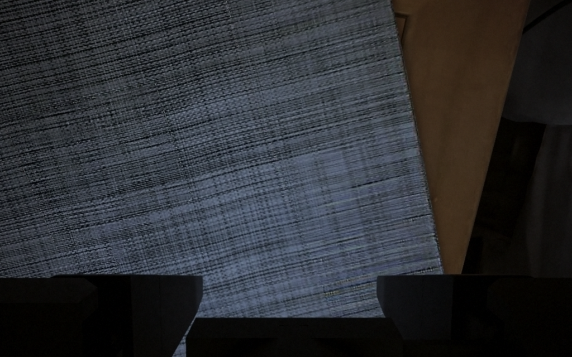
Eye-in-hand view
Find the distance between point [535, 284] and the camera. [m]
Maybe 0.113 meters.
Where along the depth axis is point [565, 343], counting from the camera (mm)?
94 millimeters from the camera.
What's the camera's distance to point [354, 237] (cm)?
Its depth is about 29.8 centimeters.
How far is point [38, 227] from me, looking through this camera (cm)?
Point [38, 227] sits about 29.8 centimeters away.
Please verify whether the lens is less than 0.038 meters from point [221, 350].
No.
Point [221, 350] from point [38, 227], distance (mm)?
approx 271 millimeters
